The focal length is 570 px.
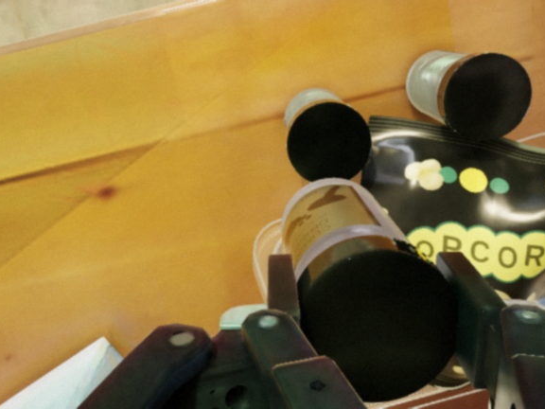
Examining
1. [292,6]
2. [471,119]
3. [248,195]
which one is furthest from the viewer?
[248,195]

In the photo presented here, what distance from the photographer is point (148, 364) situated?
0.360 feet

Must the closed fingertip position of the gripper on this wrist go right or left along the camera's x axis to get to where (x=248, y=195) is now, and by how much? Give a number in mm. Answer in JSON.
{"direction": "left", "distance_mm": 44}

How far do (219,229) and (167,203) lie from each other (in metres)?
0.041

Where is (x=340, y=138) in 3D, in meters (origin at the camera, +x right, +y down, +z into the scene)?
(0.035, -0.034, 0.297)

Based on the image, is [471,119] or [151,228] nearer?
[471,119]

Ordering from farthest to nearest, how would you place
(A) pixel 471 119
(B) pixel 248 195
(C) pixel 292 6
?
(B) pixel 248 195
(C) pixel 292 6
(A) pixel 471 119

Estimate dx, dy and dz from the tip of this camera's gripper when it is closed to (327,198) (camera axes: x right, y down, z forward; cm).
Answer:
(-0.8, -2.5, 2.9)

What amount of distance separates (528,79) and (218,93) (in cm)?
18.9

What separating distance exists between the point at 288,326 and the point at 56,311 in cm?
35.0

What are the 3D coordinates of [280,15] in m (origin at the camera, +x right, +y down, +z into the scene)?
(0.005, -0.121, 0.366)

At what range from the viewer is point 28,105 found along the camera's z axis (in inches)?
15.01

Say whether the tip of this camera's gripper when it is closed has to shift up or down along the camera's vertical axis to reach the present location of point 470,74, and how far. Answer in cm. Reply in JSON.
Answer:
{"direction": "up", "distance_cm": 8.8}

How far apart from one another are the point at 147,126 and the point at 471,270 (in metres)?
0.280

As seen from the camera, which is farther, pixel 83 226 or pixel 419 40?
pixel 83 226

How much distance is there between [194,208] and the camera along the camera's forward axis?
40.3 cm

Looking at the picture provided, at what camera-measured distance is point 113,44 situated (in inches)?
14.58

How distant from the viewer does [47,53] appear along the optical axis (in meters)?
0.372

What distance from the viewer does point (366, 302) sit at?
5.83 inches

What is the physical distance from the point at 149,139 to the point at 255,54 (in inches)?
3.65

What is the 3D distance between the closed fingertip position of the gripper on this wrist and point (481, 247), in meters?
0.155

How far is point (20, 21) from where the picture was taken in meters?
1.220

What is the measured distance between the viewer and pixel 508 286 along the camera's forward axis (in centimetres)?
30.2

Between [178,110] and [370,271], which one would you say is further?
[178,110]

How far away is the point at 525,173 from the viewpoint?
31.0 cm

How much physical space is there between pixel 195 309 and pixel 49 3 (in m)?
1.023

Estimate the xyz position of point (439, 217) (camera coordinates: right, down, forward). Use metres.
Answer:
(0.089, 0.007, 0.306)
